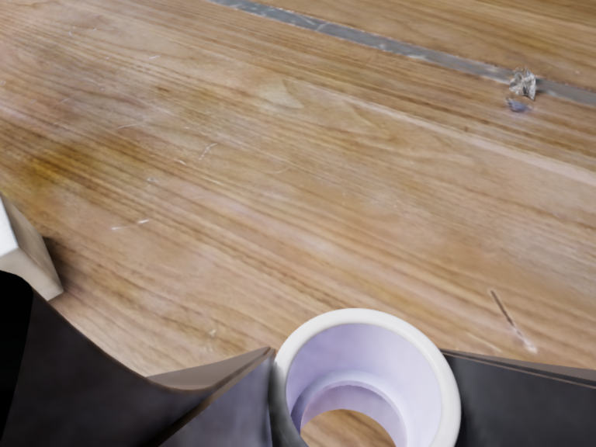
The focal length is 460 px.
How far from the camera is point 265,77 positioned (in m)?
0.377

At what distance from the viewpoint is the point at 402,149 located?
320mm

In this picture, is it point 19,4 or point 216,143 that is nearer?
point 216,143

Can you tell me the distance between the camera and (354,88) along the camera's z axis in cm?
36.2

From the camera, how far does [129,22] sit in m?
0.441

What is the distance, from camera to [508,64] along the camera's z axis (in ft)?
1.202

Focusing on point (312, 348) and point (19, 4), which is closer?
point (312, 348)

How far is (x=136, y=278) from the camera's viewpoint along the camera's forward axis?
0.896 feet

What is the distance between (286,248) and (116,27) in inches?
11.99

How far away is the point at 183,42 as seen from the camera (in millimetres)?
415

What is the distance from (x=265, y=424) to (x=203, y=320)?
18.2 centimetres

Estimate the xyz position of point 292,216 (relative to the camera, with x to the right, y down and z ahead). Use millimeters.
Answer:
(-4, -4, 292)

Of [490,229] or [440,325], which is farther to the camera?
[490,229]

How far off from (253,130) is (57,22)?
0.855 ft

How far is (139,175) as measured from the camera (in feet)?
1.056

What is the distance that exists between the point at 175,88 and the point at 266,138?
0.099 meters

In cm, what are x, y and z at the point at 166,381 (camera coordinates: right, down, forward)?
(-1.3, 1.6, 4.7)
